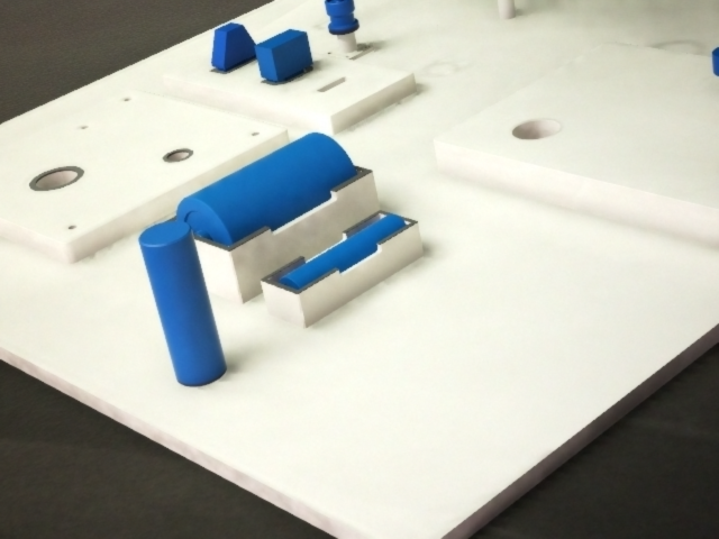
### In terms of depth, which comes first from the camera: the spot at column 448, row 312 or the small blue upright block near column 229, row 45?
the spot at column 448, row 312

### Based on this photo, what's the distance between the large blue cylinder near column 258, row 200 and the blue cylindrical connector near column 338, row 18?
around 0.20 m

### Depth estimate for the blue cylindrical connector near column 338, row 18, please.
around 0.69 m

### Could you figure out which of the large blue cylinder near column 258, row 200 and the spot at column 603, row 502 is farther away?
the large blue cylinder near column 258, row 200

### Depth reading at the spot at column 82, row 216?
around 0.57 m

